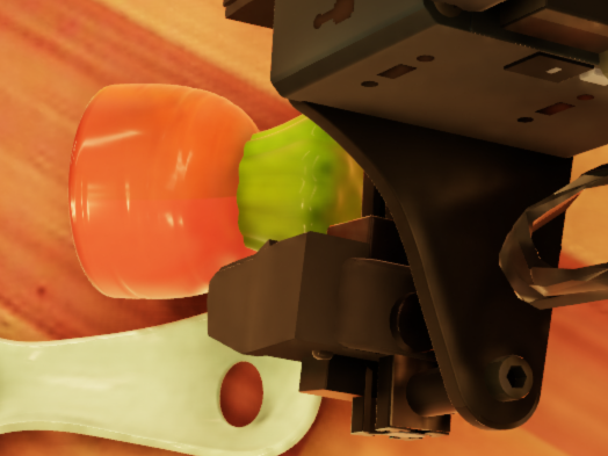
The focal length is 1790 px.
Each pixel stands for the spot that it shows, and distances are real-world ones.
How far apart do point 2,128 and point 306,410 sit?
89 mm

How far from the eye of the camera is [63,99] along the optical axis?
342 mm

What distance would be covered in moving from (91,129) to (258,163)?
1.09 inches

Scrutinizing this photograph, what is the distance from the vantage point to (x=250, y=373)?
315 mm

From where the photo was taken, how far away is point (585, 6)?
187mm

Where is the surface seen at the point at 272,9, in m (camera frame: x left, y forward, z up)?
(0.005, 0.286, 0.035)

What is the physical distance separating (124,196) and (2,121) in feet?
0.214

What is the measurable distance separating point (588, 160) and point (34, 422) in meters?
0.105

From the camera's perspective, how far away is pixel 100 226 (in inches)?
11.48

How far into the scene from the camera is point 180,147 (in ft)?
0.951

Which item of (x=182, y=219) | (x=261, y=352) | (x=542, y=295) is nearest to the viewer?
(x=542, y=295)

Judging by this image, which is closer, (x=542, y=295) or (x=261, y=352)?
(x=542, y=295)

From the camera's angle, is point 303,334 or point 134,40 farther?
point 134,40

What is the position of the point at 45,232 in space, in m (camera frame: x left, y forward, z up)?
(0.048, 0.337, -0.001)

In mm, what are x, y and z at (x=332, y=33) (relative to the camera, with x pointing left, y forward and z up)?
(-3, 204, 22)

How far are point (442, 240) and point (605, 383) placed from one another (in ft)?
0.254

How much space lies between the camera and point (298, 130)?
291 millimetres

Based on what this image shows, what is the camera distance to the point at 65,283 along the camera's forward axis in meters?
0.333

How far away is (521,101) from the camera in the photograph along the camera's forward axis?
0.699 ft

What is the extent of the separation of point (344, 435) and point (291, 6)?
110mm

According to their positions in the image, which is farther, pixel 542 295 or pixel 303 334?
pixel 303 334

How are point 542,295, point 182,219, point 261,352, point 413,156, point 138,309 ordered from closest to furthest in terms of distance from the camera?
point 542,295 → point 413,156 → point 261,352 → point 182,219 → point 138,309

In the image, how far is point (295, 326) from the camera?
0.234 metres
